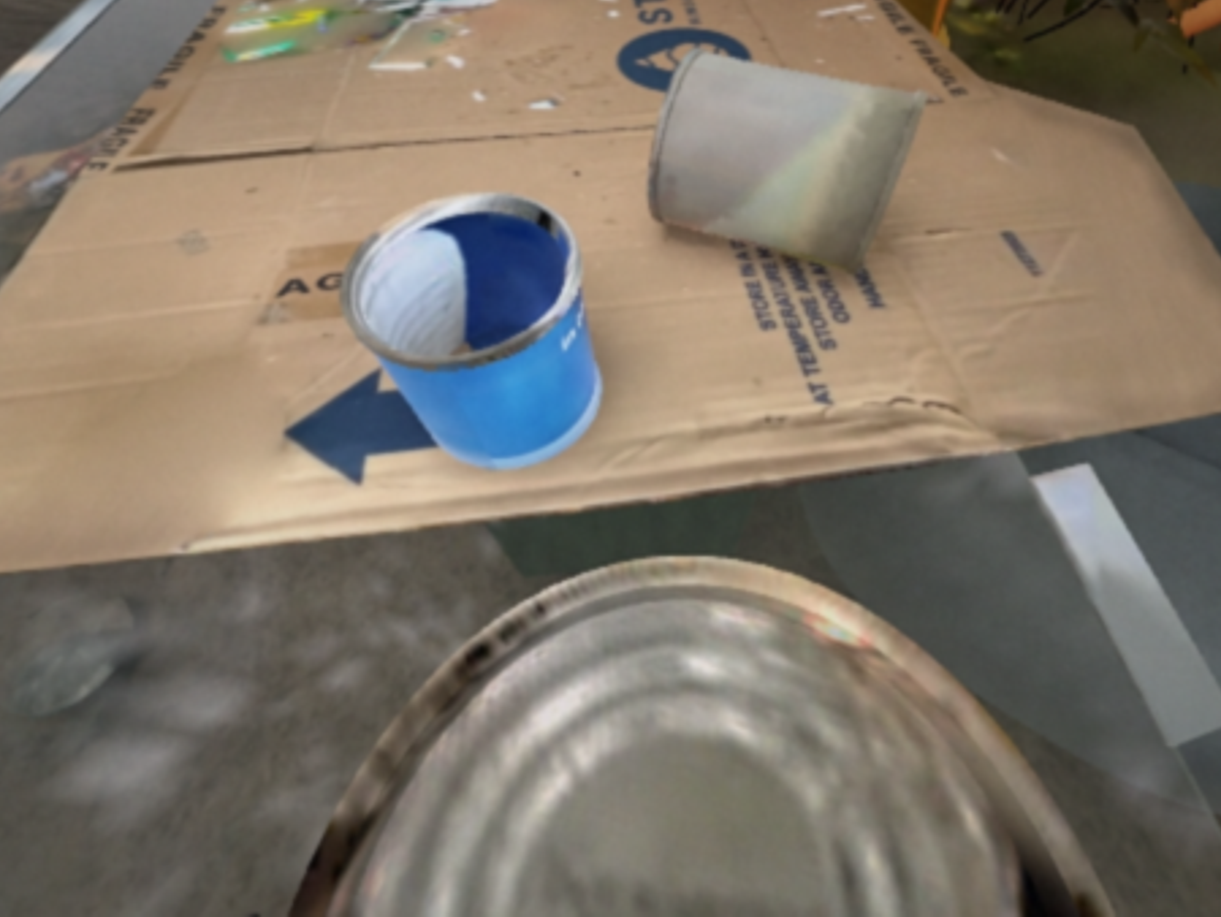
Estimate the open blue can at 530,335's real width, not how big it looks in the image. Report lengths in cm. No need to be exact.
A gripper closing on the open blue can at 530,335 needs an opening of about 6 centimeters.
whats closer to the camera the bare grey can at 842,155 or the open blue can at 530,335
The bare grey can at 842,155 and the open blue can at 530,335 differ in depth, and the closer of them is the open blue can.
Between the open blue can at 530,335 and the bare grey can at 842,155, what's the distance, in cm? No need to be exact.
The 3D distance between the open blue can at 530,335 and the bare grey can at 842,155 comes to 14 centimeters.
